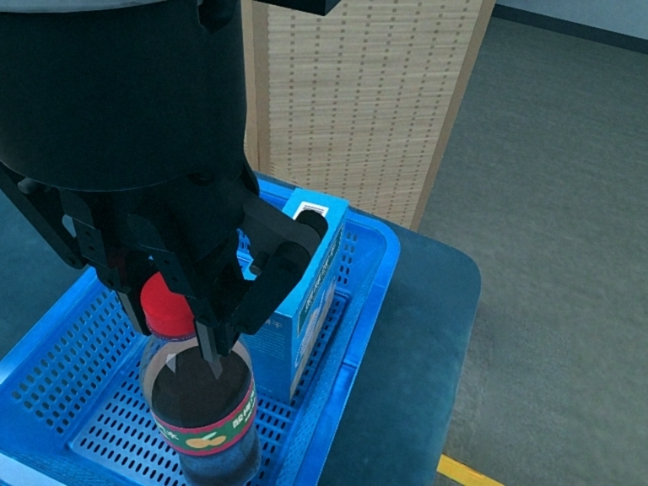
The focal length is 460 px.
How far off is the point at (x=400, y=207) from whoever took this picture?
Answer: 1508 mm
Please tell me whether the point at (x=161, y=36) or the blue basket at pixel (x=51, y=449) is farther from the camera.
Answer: the blue basket at pixel (x=51, y=449)
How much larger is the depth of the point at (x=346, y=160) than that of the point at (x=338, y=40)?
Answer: 275 mm
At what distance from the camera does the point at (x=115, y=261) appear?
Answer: 185 mm
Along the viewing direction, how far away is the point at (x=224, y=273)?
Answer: 200 mm
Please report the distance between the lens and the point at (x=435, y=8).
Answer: 1021 mm
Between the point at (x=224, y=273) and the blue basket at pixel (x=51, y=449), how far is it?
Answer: 331 mm
